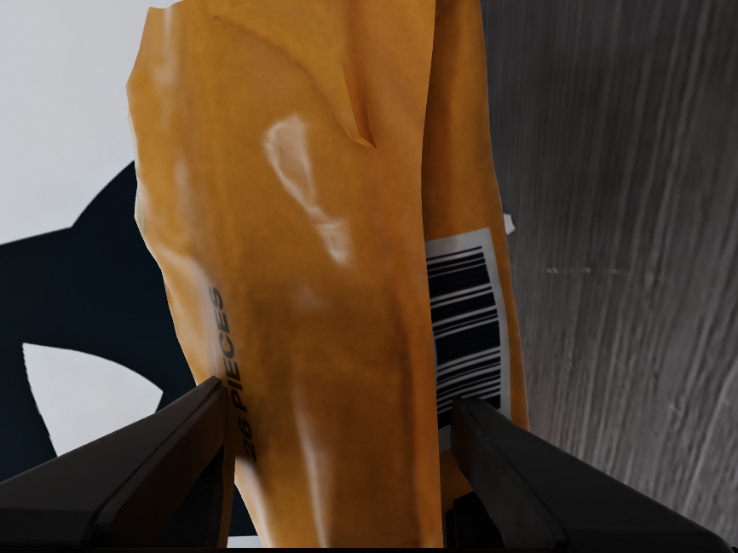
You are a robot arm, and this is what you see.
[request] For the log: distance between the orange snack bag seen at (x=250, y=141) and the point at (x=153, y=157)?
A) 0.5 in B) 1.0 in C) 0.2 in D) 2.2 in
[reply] B
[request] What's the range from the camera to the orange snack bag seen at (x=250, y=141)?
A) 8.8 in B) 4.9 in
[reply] B
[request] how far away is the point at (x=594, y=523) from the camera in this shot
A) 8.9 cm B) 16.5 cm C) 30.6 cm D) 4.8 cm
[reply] A
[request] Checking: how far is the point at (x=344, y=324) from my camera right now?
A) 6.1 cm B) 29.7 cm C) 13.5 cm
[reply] C
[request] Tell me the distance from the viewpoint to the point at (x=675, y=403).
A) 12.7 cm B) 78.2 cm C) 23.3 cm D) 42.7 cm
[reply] C
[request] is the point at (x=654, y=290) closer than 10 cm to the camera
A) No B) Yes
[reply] A
